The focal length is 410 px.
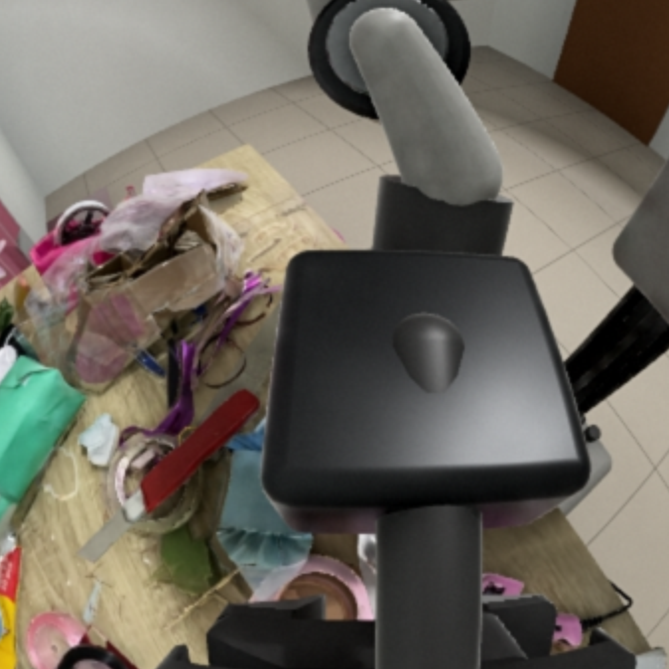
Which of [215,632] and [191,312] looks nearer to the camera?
[215,632]

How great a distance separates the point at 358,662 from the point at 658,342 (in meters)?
0.574

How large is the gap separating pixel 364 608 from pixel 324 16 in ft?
1.133

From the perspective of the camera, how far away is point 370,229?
149.3 centimetres

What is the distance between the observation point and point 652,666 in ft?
0.657

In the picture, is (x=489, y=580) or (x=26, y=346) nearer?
(x=489, y=580)

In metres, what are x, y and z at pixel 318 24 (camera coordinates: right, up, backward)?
(-0.007, 0.113, -0.119)

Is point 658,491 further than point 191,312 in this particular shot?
Yes

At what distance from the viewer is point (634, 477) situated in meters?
0.969

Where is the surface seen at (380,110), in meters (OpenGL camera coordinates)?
(0.015, 0.078, -0.126)

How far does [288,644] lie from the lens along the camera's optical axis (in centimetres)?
7.0

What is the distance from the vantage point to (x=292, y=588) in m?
0.283

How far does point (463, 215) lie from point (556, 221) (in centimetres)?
169.9

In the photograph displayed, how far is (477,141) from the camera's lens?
0.125 metres

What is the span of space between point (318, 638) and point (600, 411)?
1.333 m

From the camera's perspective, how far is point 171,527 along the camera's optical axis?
11.91 inches

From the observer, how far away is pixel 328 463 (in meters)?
0.042

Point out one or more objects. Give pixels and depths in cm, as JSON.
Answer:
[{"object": "clear bag", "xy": [88, 344], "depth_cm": 35.7}, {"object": "clear tape roll", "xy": [132, 443], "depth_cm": 34.2}, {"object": "black ribbon roll", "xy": [94, 660], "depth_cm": 22.5}]
